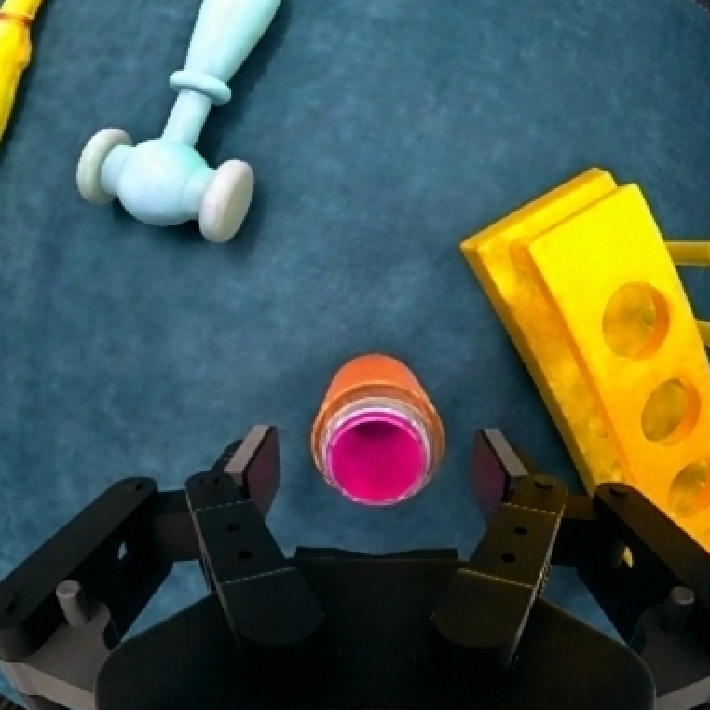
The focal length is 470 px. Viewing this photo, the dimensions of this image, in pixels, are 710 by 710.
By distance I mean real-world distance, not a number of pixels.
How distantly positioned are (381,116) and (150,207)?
0.336 ft

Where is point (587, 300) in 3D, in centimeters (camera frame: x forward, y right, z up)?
(11.3, 6.1, 1.4)

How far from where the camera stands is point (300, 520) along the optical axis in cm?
22.8

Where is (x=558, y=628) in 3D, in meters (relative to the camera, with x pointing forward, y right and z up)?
(0.059, 0.031, -0.042)

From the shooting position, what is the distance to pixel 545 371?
0.628 ft

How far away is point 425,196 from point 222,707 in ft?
0.619

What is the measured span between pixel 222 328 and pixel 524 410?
14.4 cm

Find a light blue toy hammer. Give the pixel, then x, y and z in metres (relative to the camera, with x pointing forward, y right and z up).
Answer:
(148, 185), at (0.161, -0.079, 0.065)

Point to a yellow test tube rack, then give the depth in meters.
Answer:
(651, 388), 0.116 meters

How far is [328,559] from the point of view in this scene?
8.0cm

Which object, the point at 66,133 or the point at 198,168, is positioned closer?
the point at 198,168

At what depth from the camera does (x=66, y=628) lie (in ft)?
0.206

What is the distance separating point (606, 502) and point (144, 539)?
0.109 meters

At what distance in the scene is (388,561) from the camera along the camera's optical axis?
3.14 inches

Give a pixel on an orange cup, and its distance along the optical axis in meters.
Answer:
(377, 368), 0.175 meters

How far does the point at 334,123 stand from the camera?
18.6 cm

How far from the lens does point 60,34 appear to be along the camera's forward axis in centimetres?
17.9

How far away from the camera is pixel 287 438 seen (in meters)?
0.218

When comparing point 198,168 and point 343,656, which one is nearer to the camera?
point 343,656

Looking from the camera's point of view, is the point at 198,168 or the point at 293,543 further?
the point at 293,543

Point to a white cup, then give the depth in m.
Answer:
(364, 409), 0.149 m

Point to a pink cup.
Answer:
(368,448)
